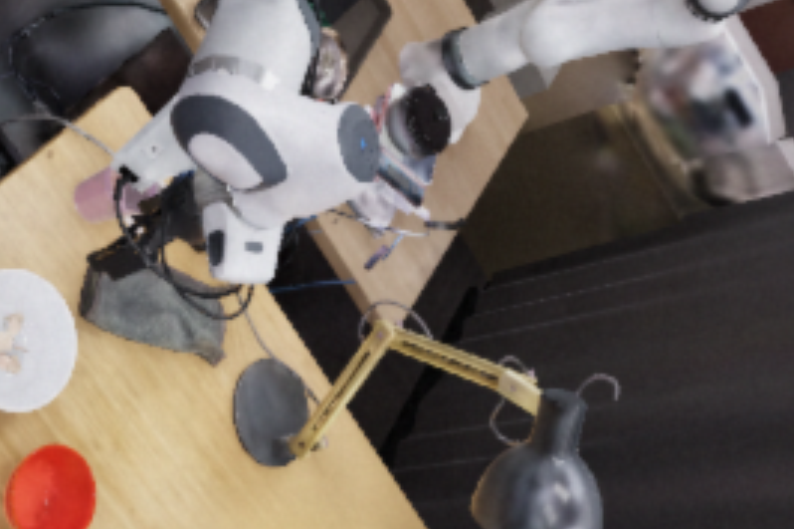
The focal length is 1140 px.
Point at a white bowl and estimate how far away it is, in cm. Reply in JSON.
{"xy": [25, 288], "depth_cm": 130.4}
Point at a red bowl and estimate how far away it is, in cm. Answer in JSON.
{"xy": [37, 494], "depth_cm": 127.4}
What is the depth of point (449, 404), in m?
3.024
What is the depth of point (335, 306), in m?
2.993
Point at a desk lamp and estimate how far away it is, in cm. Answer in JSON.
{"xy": [547, 467], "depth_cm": 126.9}
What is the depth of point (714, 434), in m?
2.379
